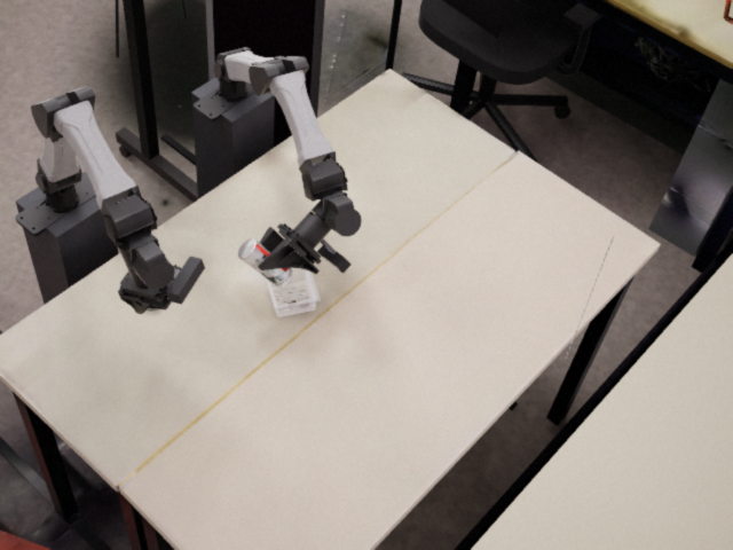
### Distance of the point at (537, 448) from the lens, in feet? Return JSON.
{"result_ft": 9.3}

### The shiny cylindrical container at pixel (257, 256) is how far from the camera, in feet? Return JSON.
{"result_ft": 6.5}

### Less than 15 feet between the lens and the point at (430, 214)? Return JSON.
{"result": true}

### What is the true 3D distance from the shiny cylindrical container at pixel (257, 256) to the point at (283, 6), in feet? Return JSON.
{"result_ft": 3.4}

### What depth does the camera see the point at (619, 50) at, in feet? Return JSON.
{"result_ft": 10.5}

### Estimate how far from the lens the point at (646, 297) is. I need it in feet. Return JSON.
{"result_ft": 10.5}

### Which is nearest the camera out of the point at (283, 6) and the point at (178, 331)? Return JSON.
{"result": "point at (178, 331)"}

